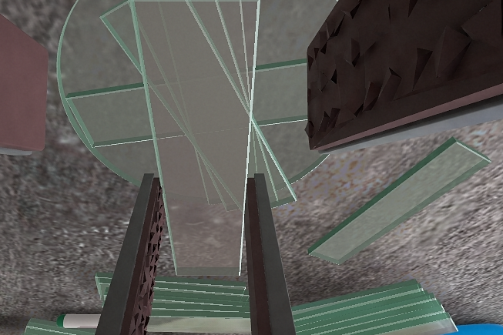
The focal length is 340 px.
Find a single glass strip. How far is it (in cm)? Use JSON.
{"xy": [360, 228], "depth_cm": 22.3}
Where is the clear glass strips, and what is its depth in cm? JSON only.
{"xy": [186, 50], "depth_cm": 8.4}
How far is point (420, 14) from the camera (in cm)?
2.7
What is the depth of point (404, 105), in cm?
3.0
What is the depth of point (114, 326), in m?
0.079
